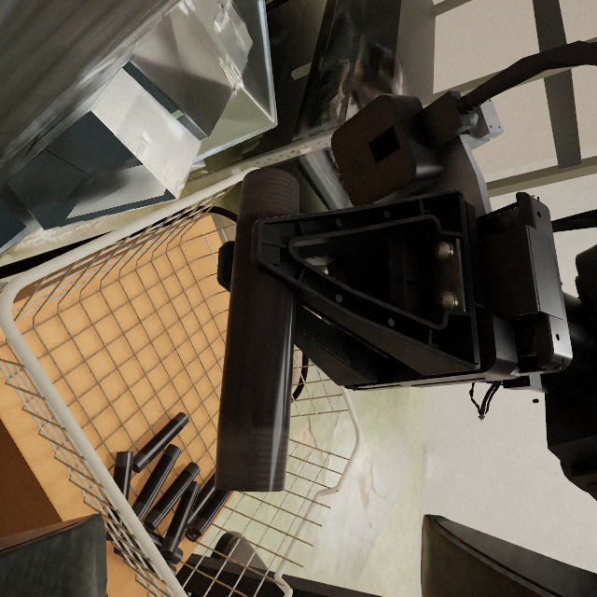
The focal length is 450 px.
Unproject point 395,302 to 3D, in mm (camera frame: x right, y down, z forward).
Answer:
(35, 1, 161)

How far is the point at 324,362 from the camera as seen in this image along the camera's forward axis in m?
0.18

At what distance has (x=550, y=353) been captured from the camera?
0.15 m

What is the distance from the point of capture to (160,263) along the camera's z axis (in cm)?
66.4

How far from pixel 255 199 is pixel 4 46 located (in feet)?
1.94

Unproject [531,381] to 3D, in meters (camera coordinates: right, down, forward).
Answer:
(0.102, 0.037, 0.199)

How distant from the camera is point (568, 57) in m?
0.16

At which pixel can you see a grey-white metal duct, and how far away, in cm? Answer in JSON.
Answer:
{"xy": [78, 200], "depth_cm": 85.6}

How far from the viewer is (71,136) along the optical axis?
90.3 cm

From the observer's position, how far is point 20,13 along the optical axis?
0.50 metres

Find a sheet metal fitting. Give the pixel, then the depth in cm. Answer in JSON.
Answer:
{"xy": [255, 97], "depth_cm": 92.4}

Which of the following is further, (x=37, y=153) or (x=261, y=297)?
(x=37, y=153)

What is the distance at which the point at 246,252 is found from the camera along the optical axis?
13.9 cm

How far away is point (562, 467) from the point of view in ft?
0.82

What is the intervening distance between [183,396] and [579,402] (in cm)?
53.5

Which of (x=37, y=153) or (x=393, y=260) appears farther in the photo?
(x=37, y=153)

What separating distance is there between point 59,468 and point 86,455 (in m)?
0.17

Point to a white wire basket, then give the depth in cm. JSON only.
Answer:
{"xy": [158, 563], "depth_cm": 41.4}

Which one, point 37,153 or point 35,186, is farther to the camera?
point 35,186

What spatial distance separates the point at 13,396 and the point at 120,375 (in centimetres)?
12.6
